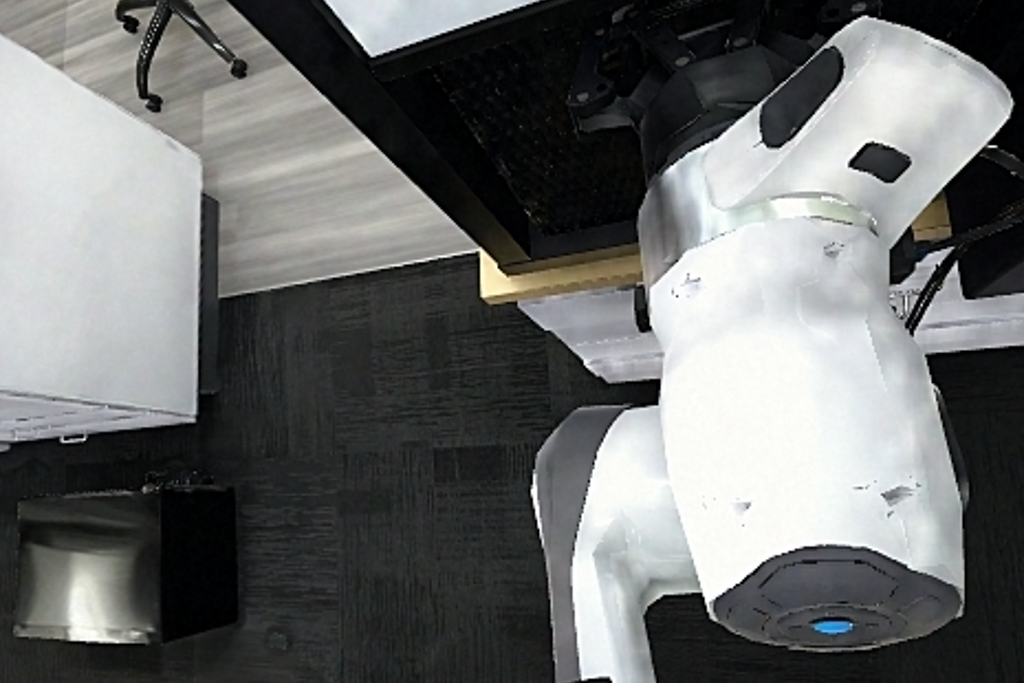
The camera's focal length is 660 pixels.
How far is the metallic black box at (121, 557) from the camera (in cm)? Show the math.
True span ≈ 59.6 cm
Edges: (17, 561), (237, 554)
Apparent span = sqrt((237 - 17)^2 + (561 - 554)^2) = 220 px
Distance = focal length * true span / apparent span = 660 * 59.6 / 220 = 178.8 cm
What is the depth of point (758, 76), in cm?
27.4
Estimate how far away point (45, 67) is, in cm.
154.6
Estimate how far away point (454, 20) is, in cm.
34.5
